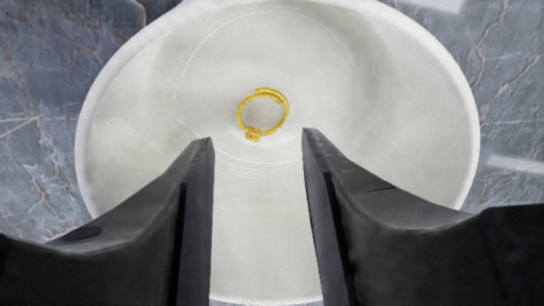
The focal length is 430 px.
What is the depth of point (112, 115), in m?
0.126
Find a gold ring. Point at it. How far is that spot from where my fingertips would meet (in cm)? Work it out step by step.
Where the fingertips would meet: pixel (252, 129), depth ~ 14.3 cm
Gold ring: pixel (256, 133), depth ~ 18.0 cm
Forward = object depth - fingertip depth = 18.0 - 14.3 = 3.7 cm
Right of the fingertips ~ 0.0 cm
Down from the fingertips ~ -0.1 cm
Total distance = sqrt(forward**2 + right**2 + down**2) = sqrt(3.7**2 + 0.0**2 + (-0.1)**2) = 3.7 cm
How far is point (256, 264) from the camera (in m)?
0.168
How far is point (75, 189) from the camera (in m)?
0.208
